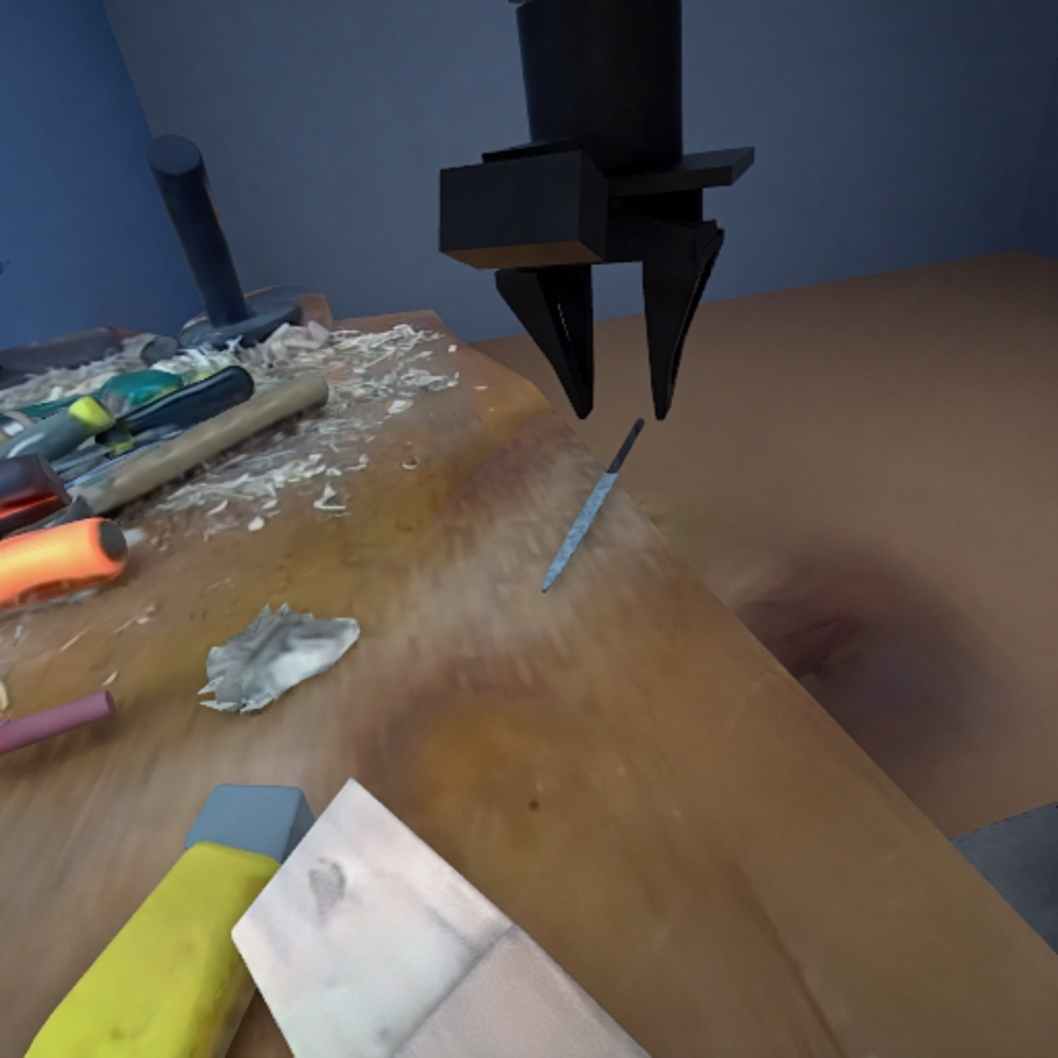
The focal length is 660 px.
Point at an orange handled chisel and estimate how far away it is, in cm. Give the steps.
Pixel: (65, 565)
Edges: (51, 527), (68, 594)
Apparent span = √((68 - 51)² + (594 - 527)²) = 69 px
Actual span ≈ 2.8 cm
Distance from the camera = focal length · actual span / apparent span = 660 · 2.8 / 69 = 26.8 cm
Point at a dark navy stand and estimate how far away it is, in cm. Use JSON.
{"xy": [176, 176], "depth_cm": 41.5}
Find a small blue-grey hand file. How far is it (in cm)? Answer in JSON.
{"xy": [585, 515], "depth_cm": 26.9}
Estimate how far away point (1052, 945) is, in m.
0.54
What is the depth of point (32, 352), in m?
0.56
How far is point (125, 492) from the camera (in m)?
0.33
